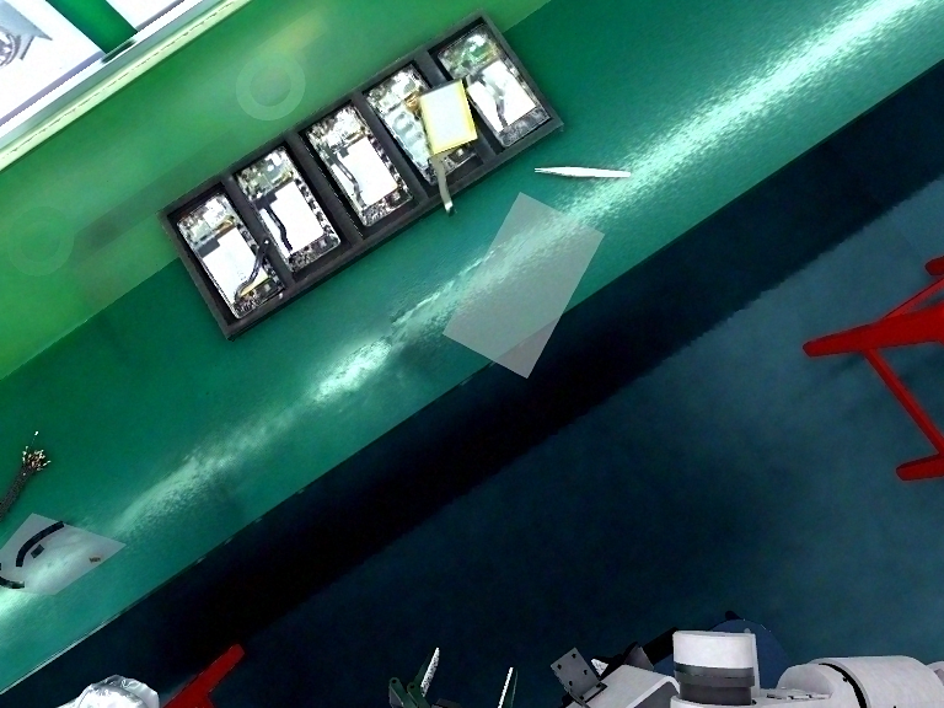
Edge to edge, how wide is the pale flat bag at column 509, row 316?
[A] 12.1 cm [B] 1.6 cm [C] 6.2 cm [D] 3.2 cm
A
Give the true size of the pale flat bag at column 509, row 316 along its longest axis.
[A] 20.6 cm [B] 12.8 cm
A
